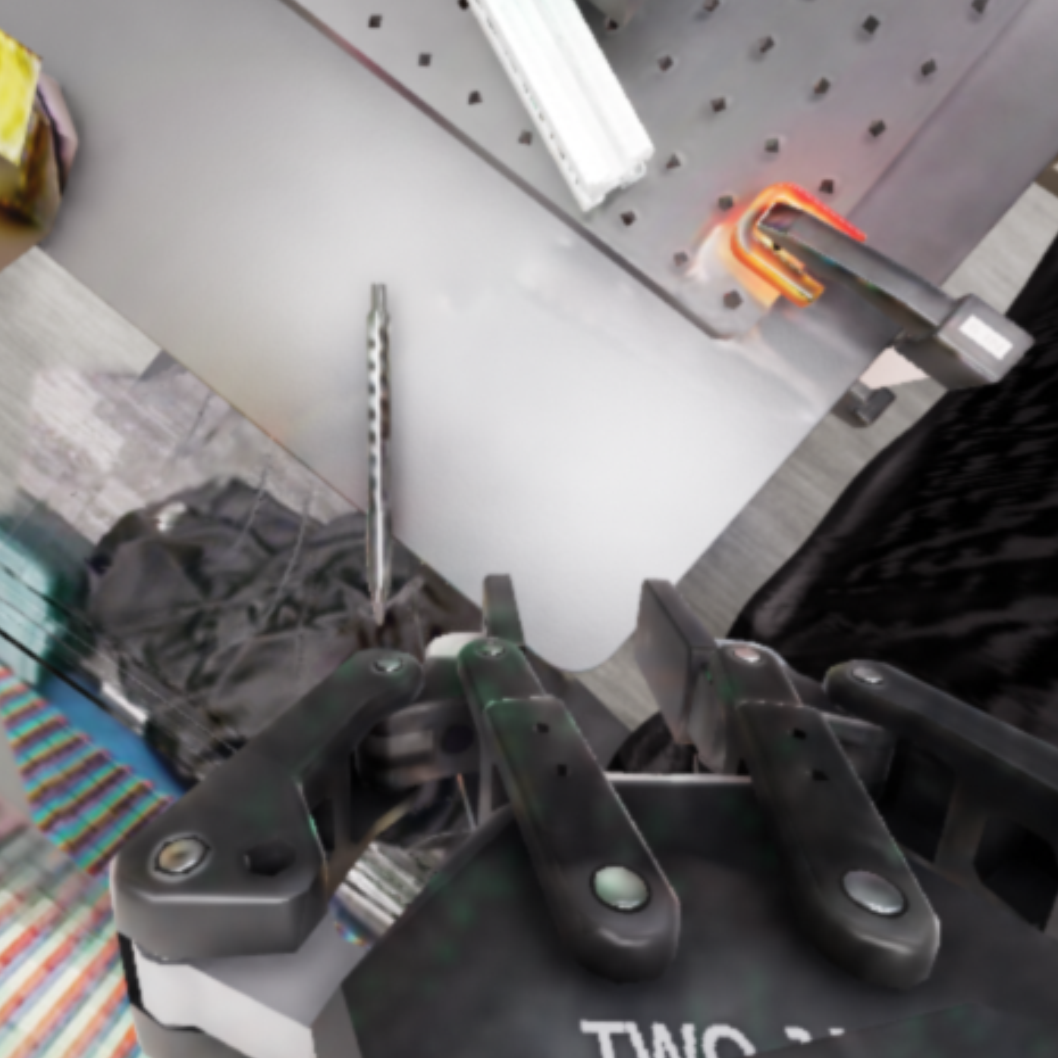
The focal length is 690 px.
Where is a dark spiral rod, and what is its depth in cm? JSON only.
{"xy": [376, 317], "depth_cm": 28.4}
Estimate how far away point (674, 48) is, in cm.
25.7
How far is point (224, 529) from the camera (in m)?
1.211
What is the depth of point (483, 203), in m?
0.284
